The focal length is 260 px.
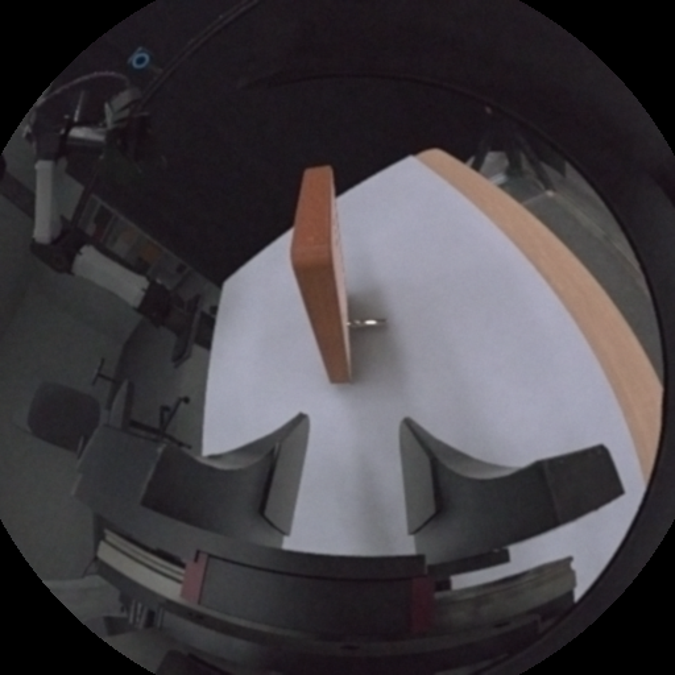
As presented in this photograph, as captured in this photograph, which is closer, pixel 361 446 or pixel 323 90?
pixel 361 446

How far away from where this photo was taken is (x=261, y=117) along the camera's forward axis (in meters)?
0.89

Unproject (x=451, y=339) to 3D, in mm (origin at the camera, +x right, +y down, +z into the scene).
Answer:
(105, 2, 227)

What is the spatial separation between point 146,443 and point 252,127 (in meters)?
1.41

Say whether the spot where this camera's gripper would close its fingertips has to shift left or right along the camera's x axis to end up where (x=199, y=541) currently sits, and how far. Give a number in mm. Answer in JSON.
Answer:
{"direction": "left", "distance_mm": 26}

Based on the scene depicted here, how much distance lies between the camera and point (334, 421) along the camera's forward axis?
258 mm

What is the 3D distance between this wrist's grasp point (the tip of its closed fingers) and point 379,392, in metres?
0.11

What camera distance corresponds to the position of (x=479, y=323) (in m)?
0.22

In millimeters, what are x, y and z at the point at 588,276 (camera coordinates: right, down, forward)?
(256, -62, 177)

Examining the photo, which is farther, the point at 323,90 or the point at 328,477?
the point at 323,90

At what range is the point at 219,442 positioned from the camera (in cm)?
34.6

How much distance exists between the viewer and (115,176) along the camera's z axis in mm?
261

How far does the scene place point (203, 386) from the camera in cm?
160.6

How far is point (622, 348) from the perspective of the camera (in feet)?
0.44

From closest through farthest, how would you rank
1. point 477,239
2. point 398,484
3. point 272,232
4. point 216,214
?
point 398,484
point 477,239
point 216,214
point 272,232

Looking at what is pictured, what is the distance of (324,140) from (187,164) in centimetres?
74.0

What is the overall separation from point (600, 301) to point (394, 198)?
1.057 ft

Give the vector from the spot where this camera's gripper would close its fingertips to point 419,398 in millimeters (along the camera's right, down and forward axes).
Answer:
(63, 12, 82)

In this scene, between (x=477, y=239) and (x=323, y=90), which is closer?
(x=477, y=239)

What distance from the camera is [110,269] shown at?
41.4 cm

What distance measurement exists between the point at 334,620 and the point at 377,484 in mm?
212

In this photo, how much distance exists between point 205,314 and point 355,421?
1451 mm

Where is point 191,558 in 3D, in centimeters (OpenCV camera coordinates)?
(-1.8, 2.8, 2.1)

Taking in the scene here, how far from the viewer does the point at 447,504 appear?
0.214ft

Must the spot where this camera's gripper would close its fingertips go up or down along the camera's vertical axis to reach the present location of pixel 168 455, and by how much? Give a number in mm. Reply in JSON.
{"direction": "up", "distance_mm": 23}

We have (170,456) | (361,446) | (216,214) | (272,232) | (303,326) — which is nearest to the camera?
(170,456)

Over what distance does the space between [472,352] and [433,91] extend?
4.597 ft
